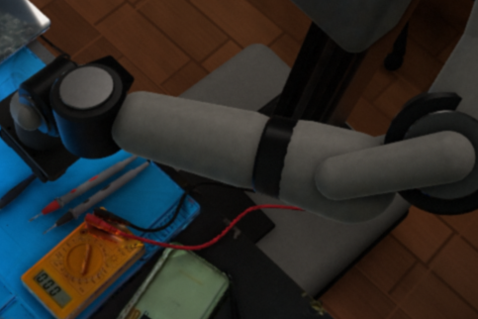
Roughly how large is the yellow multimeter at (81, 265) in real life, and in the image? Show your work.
Physical span: about 12.4 cm
Endpoints: (40, 303), (129, 221)
Span in pixels = sqrt((129 - 40)^2 + (303 - 221)^2) = 121 px
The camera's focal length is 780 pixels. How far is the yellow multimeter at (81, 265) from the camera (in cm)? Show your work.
Depth = focal length * physical span / span in pixels = 780 * 12.4 / 121 = 79.9 cm
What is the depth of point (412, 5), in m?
1.118
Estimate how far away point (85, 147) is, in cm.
65.3
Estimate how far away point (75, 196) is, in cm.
87.8
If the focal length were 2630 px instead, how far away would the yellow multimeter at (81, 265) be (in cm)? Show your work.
Depth = focal length * physical span / span in pixels = 2630 * 12.4 / 121 = 269.5 cm
